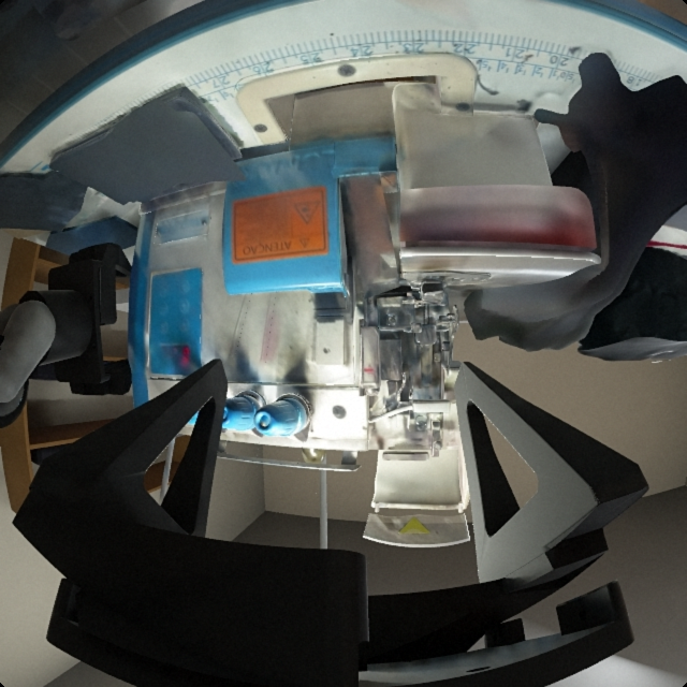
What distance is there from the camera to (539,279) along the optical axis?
17.0 cm

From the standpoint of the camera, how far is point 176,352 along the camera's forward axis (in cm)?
22.4

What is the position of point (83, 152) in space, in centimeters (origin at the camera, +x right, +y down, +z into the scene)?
(-17.1, -12.5, 14.6)

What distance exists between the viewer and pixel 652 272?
0.283 meters

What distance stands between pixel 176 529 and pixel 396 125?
223 millimetres

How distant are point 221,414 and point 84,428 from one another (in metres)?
1.900

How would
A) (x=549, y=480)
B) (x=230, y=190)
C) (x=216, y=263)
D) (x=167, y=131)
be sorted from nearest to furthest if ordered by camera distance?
(x=549, y=480)
(x=167, y=131)
(x=230, y=190)
(x=216, y=263)

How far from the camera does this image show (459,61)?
4.54 inches

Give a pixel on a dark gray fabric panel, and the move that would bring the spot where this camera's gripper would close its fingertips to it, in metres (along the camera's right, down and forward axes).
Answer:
(125, 163), offset (-0.149, -0.134, 0.048)

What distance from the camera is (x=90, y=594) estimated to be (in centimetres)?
3.3

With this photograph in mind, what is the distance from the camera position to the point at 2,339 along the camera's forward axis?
126 mm

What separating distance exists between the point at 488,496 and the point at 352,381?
0.395 ft

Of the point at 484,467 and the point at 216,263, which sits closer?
the point at 484,467

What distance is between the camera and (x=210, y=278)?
0.220 meters

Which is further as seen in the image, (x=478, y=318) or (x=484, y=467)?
(x=478, y=318)

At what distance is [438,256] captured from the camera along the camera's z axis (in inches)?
5.68

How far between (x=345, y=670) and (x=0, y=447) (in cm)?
197.5

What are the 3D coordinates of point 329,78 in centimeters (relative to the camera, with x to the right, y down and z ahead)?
(-0.8, -13.8, 13.5)
